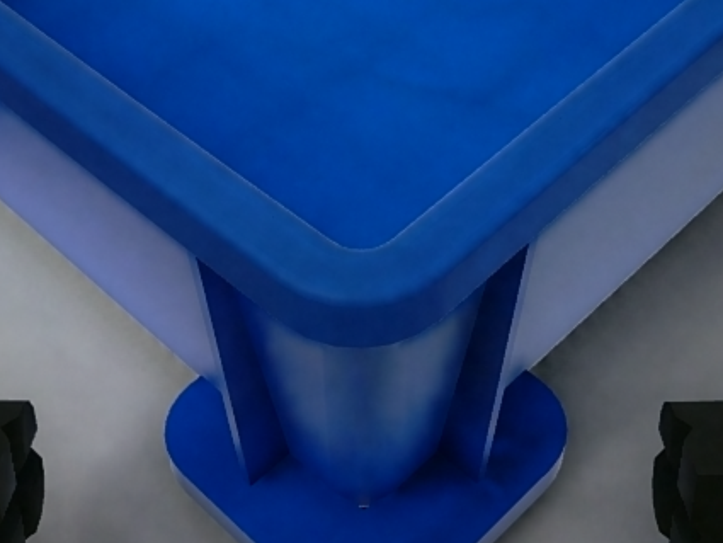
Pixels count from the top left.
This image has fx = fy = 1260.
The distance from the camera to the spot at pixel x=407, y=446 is 16.5 cm.
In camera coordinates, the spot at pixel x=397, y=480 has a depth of 17.3 cm.
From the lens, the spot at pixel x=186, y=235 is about 12.2 cm away.
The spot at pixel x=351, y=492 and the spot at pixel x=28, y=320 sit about 6.5 cm from each other.
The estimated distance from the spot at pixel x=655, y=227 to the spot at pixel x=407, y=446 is 5.7 cm.
